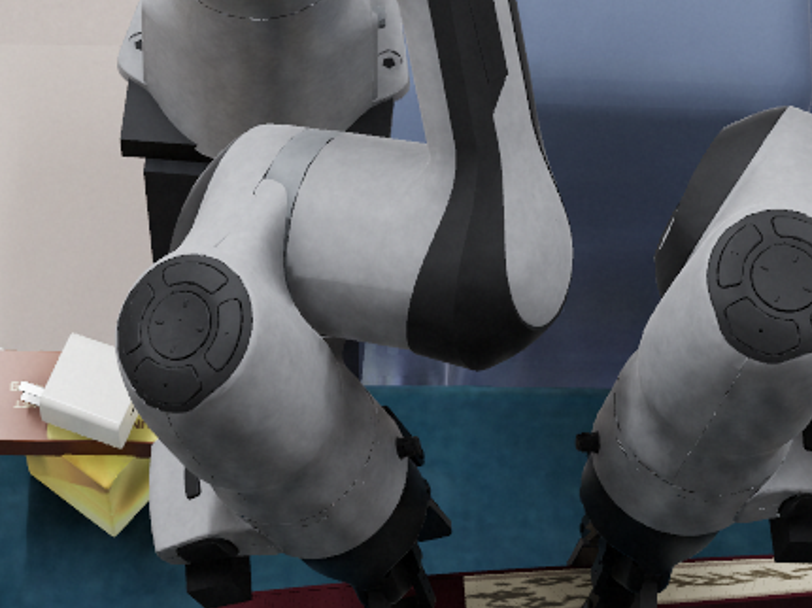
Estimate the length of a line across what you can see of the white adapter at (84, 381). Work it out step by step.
True size: about 5.4 cm
Endpoints: (68, 430), (99, 342)
Size in pixels = sqrt((99 - 68)^2 + (430 - 342)^2) = 93 px
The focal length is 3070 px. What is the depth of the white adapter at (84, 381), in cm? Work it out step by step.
Distance from the camera = focal length * true size / size in pixels = 3070 * 5.4 / 93 = 178.3 cm
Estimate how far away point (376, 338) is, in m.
1.424
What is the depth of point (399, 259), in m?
1.384
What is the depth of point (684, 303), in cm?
137.3
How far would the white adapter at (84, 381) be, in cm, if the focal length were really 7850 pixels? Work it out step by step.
Distance from the camera = focal length * true size / size in pixels = 7850 * 5.4 / 93 = 455.8 cm
